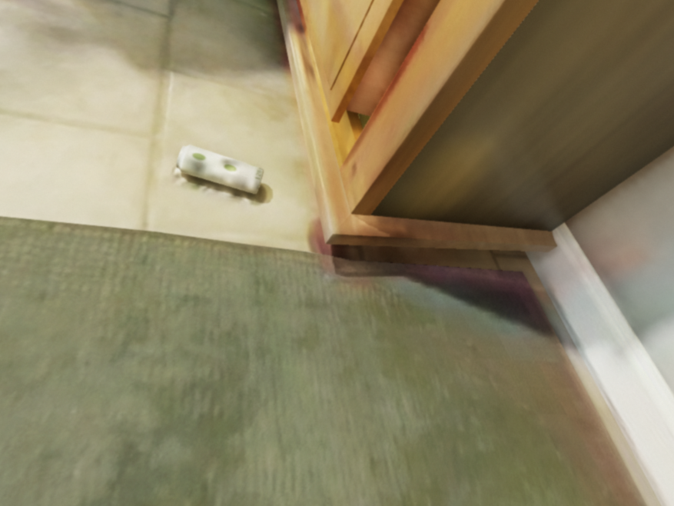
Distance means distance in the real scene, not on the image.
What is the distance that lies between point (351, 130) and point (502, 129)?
0.630 ft

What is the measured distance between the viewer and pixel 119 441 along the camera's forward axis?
0.335m

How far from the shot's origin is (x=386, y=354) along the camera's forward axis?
1.514 ft

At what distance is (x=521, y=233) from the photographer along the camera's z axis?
23.44 inches

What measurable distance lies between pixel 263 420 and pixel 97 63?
527 millimetres

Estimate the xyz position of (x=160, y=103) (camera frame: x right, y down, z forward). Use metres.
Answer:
(-0.250, -0.222, 0.535)

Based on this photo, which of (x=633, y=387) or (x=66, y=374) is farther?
(x=633, y=387)

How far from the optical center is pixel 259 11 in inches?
30.62

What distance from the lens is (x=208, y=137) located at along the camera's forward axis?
0.537 m

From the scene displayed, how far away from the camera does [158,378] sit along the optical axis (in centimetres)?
36.4

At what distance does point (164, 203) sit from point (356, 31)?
301mm

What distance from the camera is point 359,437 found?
1.319ft

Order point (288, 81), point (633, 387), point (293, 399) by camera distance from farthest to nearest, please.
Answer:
point (288, 81)
point (633, 387)
point (293, 399)

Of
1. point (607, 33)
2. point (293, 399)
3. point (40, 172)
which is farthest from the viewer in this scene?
point (40, 172)

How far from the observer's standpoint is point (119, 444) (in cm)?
33.4

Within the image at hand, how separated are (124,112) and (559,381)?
2.454 ft

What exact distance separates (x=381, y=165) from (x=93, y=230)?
1.008ft

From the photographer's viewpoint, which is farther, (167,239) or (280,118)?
(280,118)

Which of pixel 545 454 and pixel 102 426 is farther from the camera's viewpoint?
pixel 545 454

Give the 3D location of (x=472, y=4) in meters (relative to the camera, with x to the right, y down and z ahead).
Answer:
(0.114, -0.208, 0.263)

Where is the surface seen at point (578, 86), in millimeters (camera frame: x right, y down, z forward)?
(251, -173, 322)

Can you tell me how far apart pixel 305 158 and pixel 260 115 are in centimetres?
10.7

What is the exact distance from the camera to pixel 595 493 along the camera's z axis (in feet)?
1.557
